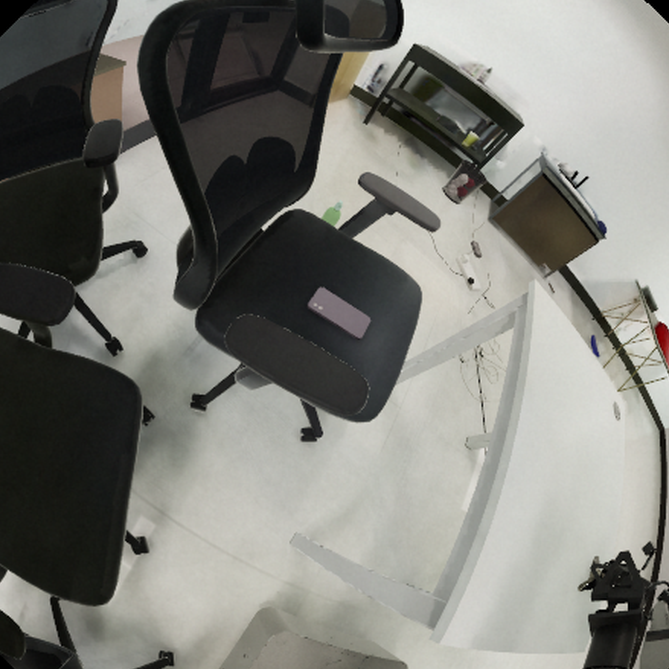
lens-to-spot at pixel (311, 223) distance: 0.853m
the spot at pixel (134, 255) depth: 1.022m
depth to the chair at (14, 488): 0.317m
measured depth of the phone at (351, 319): 0.739m
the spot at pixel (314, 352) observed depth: 0.510m
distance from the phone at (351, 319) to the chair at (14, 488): 0.821m
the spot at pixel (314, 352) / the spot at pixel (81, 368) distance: 0.455m
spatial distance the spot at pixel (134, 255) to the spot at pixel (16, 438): 0.843m
